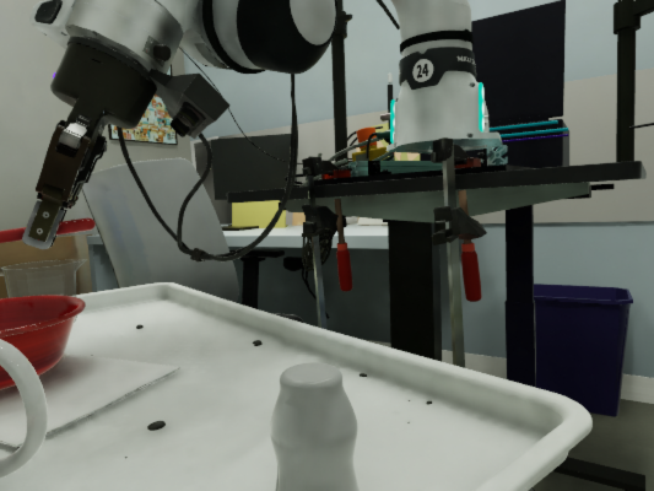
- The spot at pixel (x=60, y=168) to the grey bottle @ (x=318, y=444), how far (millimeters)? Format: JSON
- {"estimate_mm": 297}
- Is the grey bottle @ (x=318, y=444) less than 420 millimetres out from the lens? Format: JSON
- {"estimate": true}
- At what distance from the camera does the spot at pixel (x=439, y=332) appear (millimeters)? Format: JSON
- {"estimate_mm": 742}
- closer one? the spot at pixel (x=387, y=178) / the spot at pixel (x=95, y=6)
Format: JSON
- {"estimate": "spot at pixel (x=95, y=6)"}
